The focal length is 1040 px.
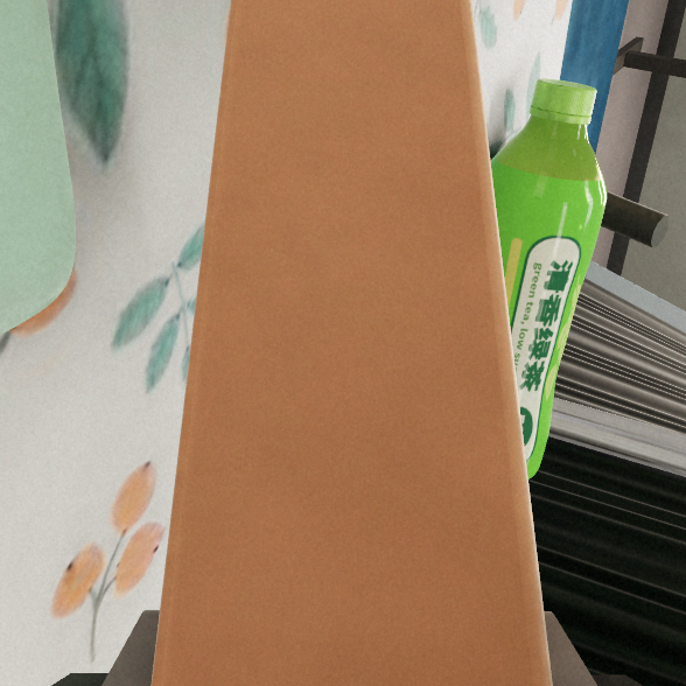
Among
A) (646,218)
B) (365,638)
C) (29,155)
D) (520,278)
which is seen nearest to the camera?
(365,638)

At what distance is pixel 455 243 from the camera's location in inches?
3.22

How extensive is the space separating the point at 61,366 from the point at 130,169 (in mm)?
51

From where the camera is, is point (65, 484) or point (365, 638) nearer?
point (365, 638)

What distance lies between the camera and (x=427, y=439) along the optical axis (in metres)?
0.070

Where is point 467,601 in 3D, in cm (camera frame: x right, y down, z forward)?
(0.8, 1.6, 6.3)

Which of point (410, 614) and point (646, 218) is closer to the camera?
point (410, 614)

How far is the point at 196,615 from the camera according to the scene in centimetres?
6.2

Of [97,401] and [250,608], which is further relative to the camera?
[97,401]

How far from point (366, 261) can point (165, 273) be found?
0.209 m

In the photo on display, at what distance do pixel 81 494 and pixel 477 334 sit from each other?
21.9cm

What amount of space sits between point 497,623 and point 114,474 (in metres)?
0.239

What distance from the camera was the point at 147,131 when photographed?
0.843 ft

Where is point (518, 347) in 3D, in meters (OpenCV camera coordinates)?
(0.090, 0.002, 0.533)

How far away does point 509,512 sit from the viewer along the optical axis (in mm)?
67

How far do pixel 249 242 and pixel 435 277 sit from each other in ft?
0.048

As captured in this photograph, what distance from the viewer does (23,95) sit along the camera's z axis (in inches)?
7.20

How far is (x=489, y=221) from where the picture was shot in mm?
83

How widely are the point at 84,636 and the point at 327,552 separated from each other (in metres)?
0.257

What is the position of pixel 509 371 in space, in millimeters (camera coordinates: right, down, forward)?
(12, 2, 74)

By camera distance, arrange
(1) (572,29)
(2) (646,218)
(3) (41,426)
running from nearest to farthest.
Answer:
(3) (41,426)
(1) (572,29)
(2) (646,218)

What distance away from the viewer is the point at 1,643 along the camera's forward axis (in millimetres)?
262

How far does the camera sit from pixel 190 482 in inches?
2.66
